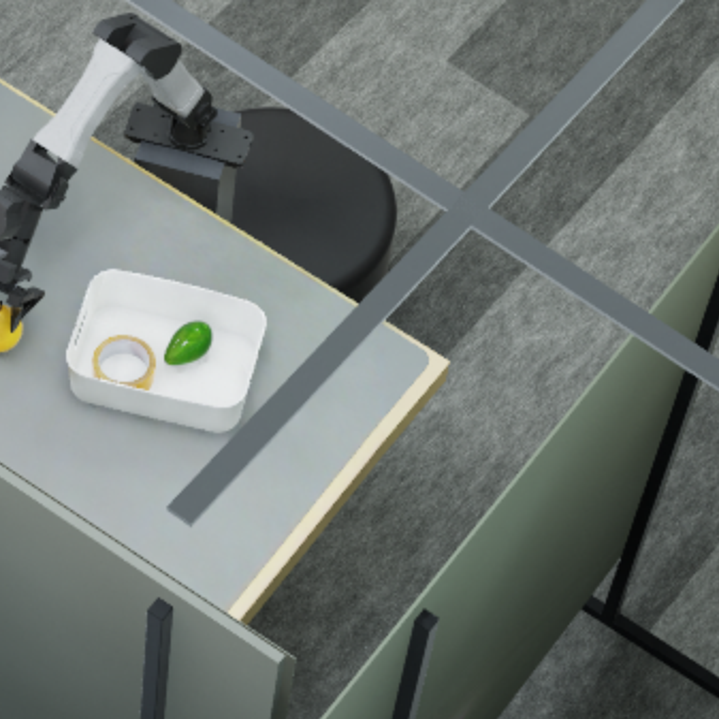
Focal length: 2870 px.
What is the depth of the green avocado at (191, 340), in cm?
443.1
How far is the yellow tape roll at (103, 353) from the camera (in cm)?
437.3
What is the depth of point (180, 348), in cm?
437.6
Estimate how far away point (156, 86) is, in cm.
440.0
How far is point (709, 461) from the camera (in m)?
5.397
